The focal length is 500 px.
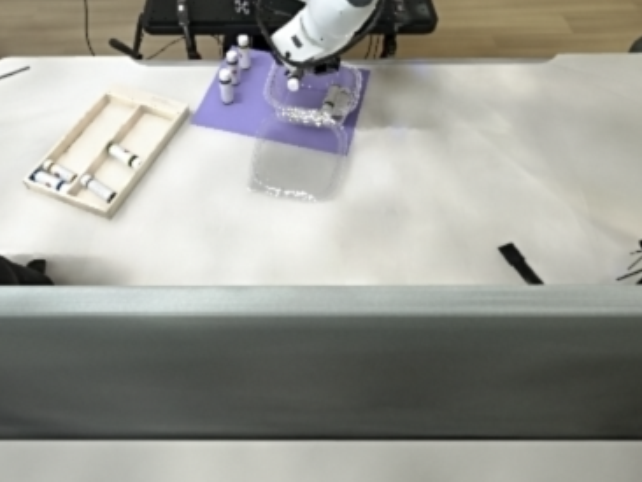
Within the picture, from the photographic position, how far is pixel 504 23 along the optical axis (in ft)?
7.80

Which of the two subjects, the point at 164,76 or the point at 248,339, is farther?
the point at 164,76

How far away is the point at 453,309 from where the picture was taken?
14.27 inches

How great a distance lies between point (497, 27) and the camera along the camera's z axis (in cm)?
236.2

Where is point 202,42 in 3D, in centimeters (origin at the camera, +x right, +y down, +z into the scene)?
(-56.5, -94.3, 220.2)

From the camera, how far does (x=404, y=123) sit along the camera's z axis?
3.302ft

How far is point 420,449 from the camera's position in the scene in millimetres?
703

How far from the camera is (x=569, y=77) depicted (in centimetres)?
110.3

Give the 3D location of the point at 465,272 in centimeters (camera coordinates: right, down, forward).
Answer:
(22.7, 4.1, 84.1)

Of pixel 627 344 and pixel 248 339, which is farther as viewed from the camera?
pixel 627 344

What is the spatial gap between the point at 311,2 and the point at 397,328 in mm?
516

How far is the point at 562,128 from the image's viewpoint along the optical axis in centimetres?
102.1

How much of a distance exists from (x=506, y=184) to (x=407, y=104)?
25.9 centimetres

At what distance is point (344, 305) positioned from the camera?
0.36m

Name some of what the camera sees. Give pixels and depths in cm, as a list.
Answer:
- clear plastic box (279,158): 91.3 cm
- beige compartment tray (88,142): 93.3 cm

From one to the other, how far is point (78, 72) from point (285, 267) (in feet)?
2.21

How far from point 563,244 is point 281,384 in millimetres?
602
